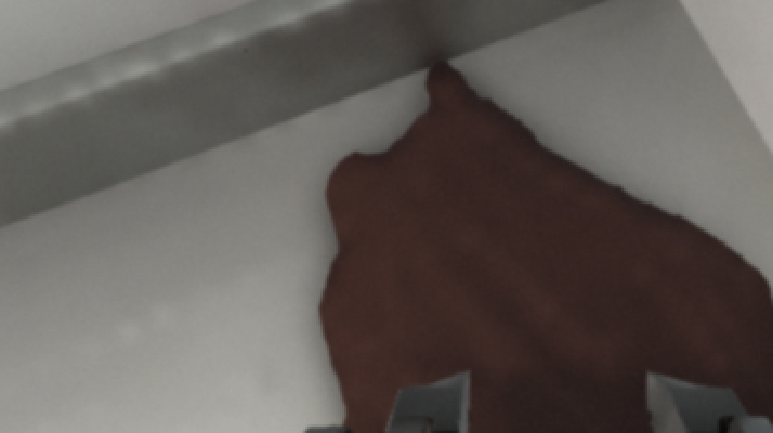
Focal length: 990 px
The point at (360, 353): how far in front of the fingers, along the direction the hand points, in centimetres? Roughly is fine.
The point at (360, 353) is 2 cm ahead.
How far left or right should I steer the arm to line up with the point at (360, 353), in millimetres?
Maybe 48 mm to the left.
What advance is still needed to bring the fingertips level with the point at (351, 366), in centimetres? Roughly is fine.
2 cm along the approach axis.
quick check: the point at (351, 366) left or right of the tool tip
Left for the point at (351, 366).
